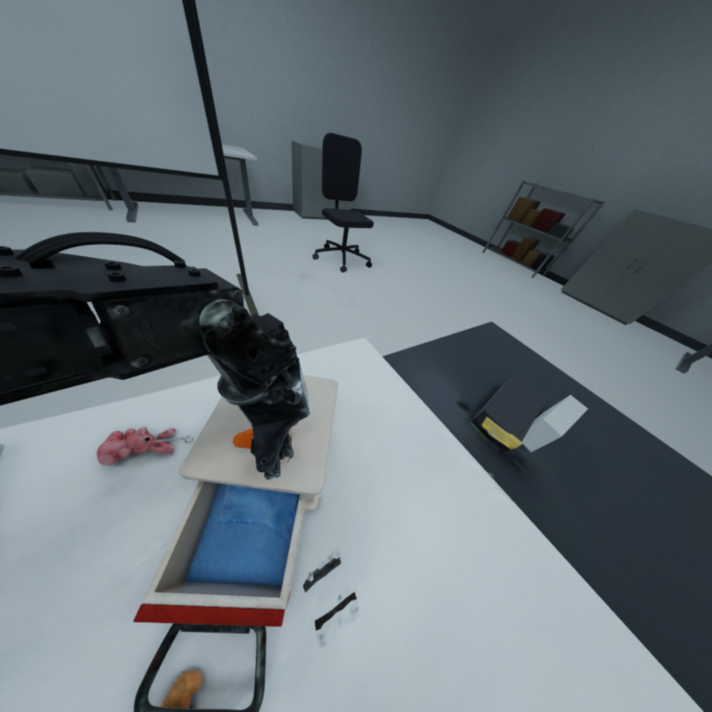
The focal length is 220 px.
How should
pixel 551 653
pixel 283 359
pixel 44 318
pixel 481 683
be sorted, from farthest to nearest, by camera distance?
1. pixel 551 653
2. pixel 481 683
3. pixel 283 359
4. pixel 44 318

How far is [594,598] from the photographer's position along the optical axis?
0.977ft

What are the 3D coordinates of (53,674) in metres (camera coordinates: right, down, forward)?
(-0.270, 0.285, 0.193)

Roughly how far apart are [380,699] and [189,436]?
15.08 inches

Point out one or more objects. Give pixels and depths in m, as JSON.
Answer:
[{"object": "pink rabbit", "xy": [136, 446], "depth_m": 0.306}, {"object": "orange brown toy croissant", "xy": [178, 700], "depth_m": 0.187}, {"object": "wooden drawer box", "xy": [240, 601], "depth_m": 0.182}]

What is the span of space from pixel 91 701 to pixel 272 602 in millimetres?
182

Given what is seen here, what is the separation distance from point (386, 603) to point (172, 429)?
38.4 cm

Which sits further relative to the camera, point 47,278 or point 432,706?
point 432,706

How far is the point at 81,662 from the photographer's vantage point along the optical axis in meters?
0.200

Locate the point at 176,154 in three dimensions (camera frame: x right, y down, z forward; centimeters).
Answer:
(-88.7, -99.7, 106.9)

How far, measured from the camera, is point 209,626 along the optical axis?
19.3 cm

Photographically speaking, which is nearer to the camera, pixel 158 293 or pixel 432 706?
pixel 158 293

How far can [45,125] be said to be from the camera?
34.00 inches

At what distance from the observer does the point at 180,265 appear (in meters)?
0.099

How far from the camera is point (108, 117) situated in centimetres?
91.6

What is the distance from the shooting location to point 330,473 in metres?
0.348

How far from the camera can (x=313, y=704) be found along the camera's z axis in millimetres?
206

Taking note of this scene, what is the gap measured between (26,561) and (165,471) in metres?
0.126
